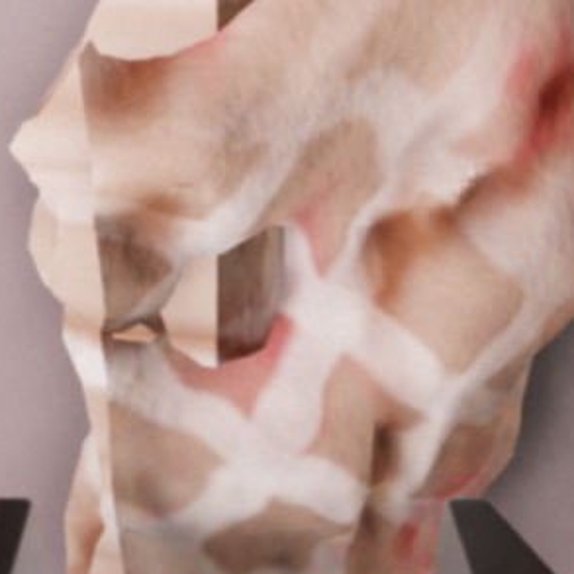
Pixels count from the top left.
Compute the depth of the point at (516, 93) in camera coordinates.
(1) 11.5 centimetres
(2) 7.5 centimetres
(1) 11.5 centimetres
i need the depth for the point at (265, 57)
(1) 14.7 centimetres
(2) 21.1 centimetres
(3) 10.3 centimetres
(3) 10.3 centimetres
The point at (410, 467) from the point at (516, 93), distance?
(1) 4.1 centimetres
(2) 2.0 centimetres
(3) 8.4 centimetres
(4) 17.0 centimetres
(1) 4.1 centimetres
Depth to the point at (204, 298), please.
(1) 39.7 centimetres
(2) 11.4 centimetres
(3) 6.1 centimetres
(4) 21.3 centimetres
(2) 11.4 centimetres
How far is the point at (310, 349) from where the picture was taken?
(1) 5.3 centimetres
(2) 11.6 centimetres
(2) 11.6 centimetres
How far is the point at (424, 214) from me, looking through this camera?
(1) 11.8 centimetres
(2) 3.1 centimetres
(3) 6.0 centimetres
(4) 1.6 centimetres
(1) 11.8 centimetres
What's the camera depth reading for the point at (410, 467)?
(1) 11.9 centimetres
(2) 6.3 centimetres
(1) 11.9 centimetres
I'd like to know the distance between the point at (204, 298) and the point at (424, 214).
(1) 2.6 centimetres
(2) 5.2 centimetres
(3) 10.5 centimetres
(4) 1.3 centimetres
(1) 2.6 centimetres
